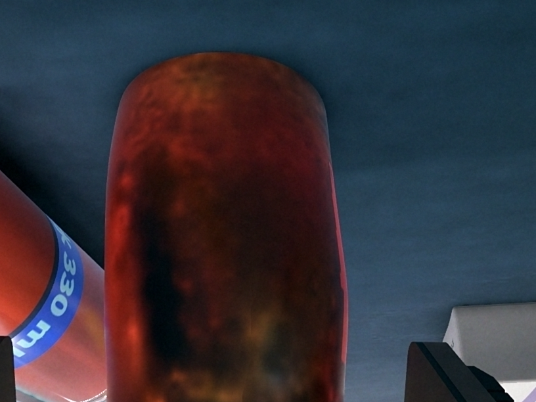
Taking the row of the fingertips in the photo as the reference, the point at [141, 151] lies above it.
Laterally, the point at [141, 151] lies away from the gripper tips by 1.6 cm left.
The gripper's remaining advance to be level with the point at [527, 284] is 14.5 cm.
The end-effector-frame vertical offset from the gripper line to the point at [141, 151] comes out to 4.7 cm up.
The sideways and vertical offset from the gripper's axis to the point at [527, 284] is 13.9 cm right and 2.8 cm down.
